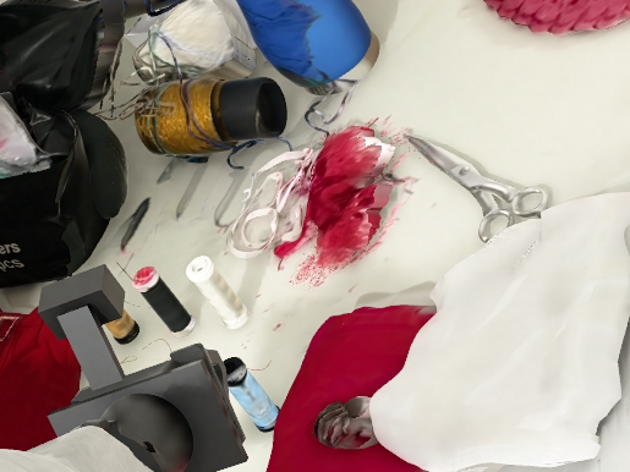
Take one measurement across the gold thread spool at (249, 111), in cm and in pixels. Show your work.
Actual span ≈ 7.4 cm
Opposite edges: (188, 111), (287, 111)
Span in pixels = 287 - 188 = 99 px
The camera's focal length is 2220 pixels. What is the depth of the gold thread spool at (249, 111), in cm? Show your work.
Distance = focal length · actual span / span in pixels = 2220 · 7.4 / 99 = 165.9 cm
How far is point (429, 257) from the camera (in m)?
1.478
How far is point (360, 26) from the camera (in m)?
1.631
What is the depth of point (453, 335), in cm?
134.5
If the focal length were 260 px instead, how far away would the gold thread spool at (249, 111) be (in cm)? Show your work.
Distance = focal length · actual span / span in pixels = 260 · 7.4 / 99 = 19.4 cm
